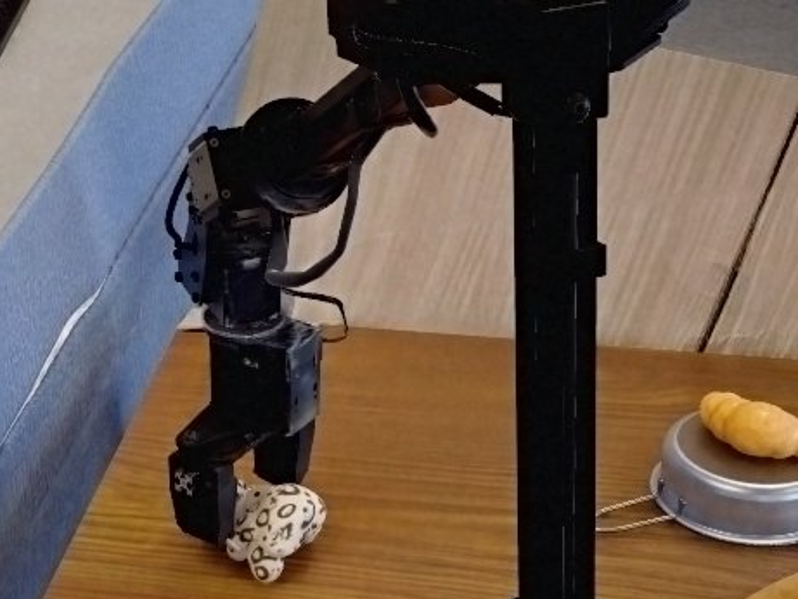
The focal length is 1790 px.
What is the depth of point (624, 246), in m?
1.060
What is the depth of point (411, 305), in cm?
110.8
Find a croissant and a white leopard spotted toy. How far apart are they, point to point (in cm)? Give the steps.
Croissant: at (778, 433), depth ≈ 90.3 cm
White leopard spotted toy: at (284, 518), depth ≈ 87.9 cm
Difference across the image ≈ 25.3 cm
Depth difference = 90.3 - 87.9 = 2.4 cm
Total distance = √(difference across the image² + depth difference²) = √(25.3² + 2.4²) = 25.4 cm
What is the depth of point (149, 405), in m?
1.044
